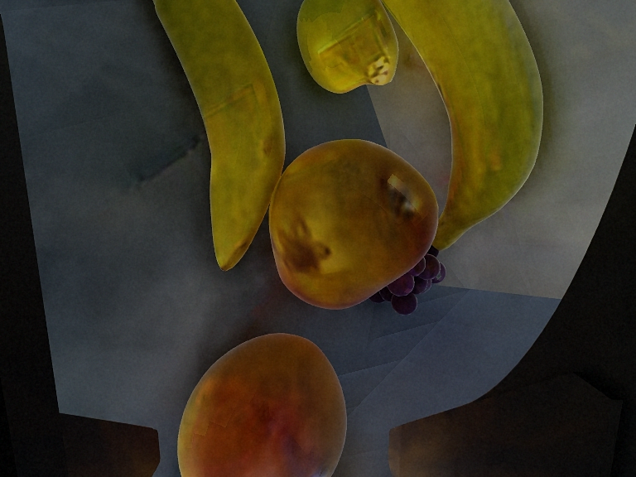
The yellow banana at pixel (498, 48) lies at roughly 139 millimetres from the camera.
Looking at the spot at (297, 462) and the yellow fruit at pixel (228, 107), what sits nearer the lens is the spot at (297, 462).
The rounded fruit at pixel (349, 252) appears at a camera distance of 130 millimetres.
Measured from the camera, the spot at (281, 138) is 156 millimetres away.
The camera sees the spot at (252, 78) at a depth of 145 millimetres.
Looking through the camera, the spot at (31, 68) is about 132 millimetres away.
The actual distance between the yellow banana at pixel (498, 48) and the spot at (56, 135) is close to 177 millimetres.
For the spot at (56, 135) versus the spot at (166, 425), closer to the camera is the spot at (56, 135).
